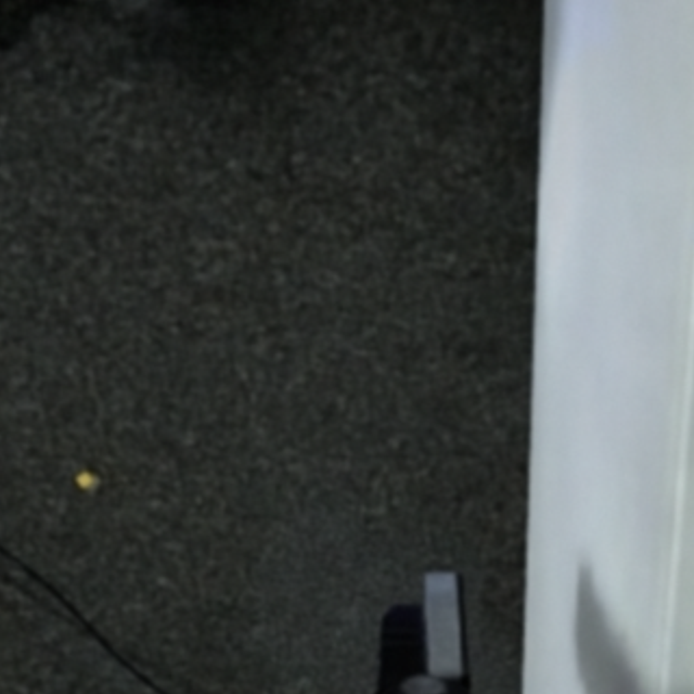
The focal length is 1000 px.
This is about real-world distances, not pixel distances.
point-to-point distance the spot at pixel (415, 588)–the spot at pixel (139, 72) ... 54.4 cm.
distance camera to the spot at pixel (612, 617) ... 15.4 cm.
the spot at pixel (139, 72) depth estimate ... 94.3 cm.
measured depth of the spot at pixel (473, 343) ... 95.3 cm.
measured distance the spot at pixel (612, 617) to the spot at pixel (133, 66) ... 86.8 cm.
viewer distance to the spot at pixel (415, 588) ... 99.2 cm.
the spot at pixel (402, 508) distance to camera ... 98.1 cm.
line length the spot at pixel (57, 94) to the spot at pixel (402, 508) ... 49.0 cm.
